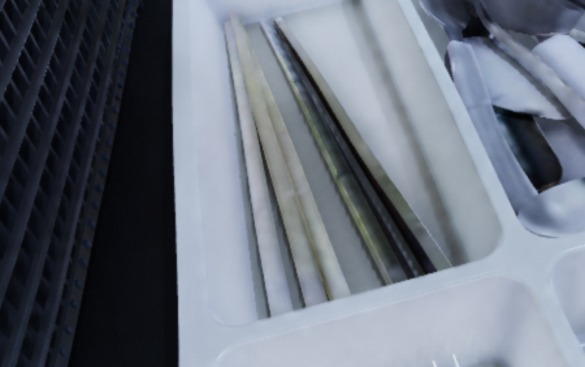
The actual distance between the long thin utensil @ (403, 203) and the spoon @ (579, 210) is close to 6.4 centimeters.
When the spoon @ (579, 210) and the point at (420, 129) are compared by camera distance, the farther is the point at (420, 129).
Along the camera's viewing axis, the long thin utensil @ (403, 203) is 23.4 centimeters out.
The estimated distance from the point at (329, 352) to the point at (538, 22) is 17.0 centimeters.
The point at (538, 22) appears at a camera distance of 25.9 centimeters.
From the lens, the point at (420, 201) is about 24.2 centimeters away.
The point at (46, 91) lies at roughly 24.2 centimeters from the camera.
